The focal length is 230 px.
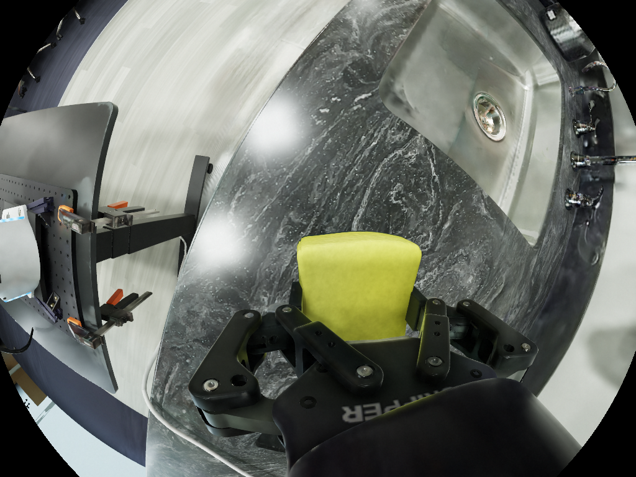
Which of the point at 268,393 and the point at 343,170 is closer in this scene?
the point at 343,170

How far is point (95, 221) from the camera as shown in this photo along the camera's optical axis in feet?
0.811

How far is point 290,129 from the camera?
201 millimetres

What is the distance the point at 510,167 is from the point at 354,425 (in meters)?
0.588

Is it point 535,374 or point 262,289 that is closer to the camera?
point 262,289

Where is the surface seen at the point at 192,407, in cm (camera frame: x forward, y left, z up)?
(23.8, 18.0, -24.3)

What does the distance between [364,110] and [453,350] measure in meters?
0.337

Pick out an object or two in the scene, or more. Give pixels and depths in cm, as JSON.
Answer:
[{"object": "white power cable", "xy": [148, 370], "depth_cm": 25.5}]

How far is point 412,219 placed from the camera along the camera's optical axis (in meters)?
0.231

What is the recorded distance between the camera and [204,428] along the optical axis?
0.247 metres

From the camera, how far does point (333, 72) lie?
0.641 ft

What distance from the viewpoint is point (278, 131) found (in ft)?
0.656

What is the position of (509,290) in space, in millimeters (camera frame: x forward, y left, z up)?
(273, -303, -82)

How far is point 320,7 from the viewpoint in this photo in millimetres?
884

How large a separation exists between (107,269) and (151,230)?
2.871 ft

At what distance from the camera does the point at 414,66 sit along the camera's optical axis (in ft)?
1.087

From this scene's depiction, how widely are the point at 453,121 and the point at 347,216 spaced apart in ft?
1.132

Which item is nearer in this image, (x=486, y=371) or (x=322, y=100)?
(x=486, y=371)
